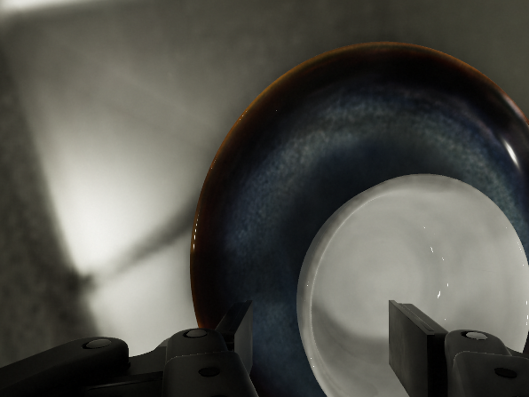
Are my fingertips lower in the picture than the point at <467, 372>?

No.

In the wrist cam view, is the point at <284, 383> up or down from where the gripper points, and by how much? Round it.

Down 2 inches.

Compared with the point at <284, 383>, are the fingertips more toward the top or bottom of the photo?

Top.

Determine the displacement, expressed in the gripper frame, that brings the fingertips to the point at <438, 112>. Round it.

Right 3 inches, up 4 inches, forward 4 inches.

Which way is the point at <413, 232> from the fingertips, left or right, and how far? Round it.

Right 2 inches.

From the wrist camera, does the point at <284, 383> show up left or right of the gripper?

Left.

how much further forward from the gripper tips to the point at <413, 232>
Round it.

3 inches.

